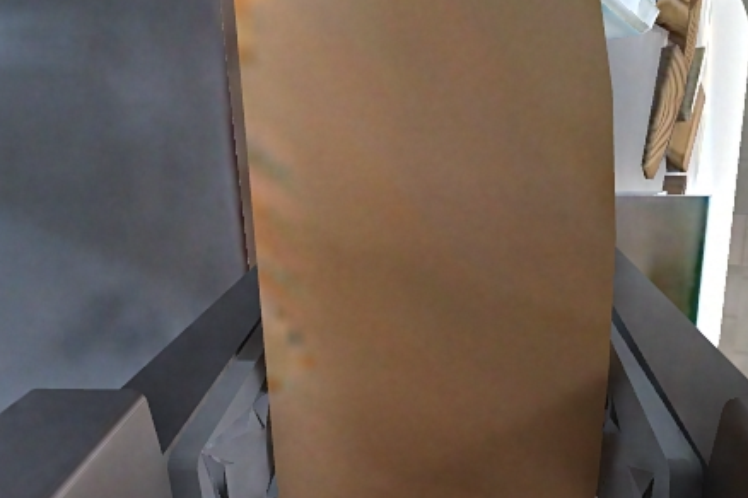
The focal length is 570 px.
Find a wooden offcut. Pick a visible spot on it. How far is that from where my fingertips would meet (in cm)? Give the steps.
Where the fingertips would meet: pixel (442, 307), depth: about 7.3 cm
Wooden offcut: pixel (665, 79), depth: about 50.1 cm
Ahead = object depth - fingertip depth = 50.1 - 7.3 = 42.8 cm
Right of the fingertips: about 21.2 cm
Down from the fingertips: about -20.8 cm
Straight-line distance = sqrt(ahead^2 + right^2 + down^2) = sqrt(42.8^2 + 21.2^2 + (-20.8)^2) = 52.1 cm
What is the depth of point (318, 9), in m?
0.04
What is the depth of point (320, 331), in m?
0.04
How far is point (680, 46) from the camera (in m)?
0.52
